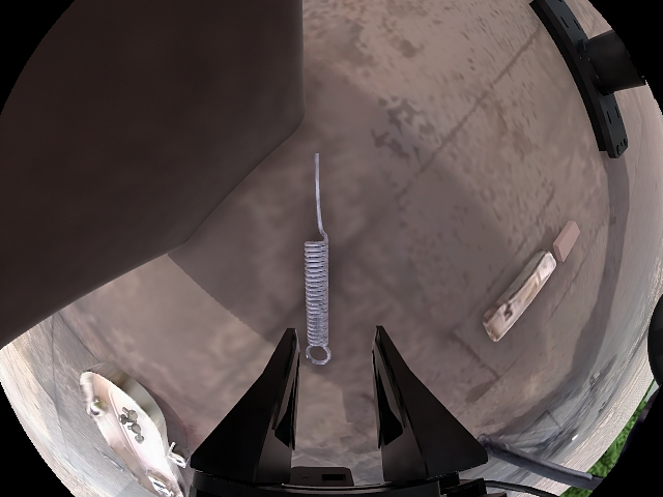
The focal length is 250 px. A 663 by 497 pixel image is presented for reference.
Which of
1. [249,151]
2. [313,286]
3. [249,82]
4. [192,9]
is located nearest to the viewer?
[192,9]

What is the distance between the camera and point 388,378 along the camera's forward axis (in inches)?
3.19

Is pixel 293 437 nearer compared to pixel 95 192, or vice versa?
pixel 95 192

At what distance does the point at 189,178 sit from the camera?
7.2cm

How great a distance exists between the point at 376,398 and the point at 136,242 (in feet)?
0.407

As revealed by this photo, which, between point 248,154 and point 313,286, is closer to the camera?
point 248,154

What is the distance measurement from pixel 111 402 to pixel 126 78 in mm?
332

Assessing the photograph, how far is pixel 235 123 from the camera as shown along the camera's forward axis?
0.066 meters

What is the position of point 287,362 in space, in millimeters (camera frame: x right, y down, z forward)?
(-18, 47, 92)

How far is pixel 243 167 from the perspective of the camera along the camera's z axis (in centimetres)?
11.2

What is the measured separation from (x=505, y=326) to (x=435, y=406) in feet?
0.441

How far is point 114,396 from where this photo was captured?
0.520ft

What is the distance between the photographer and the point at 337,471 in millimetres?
116

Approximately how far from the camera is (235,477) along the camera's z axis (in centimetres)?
4.2

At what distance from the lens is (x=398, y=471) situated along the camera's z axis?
6.4 cm

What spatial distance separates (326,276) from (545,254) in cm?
17.3

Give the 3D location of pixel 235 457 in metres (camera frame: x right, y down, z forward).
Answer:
(-0.027, 0.059, 0.048)
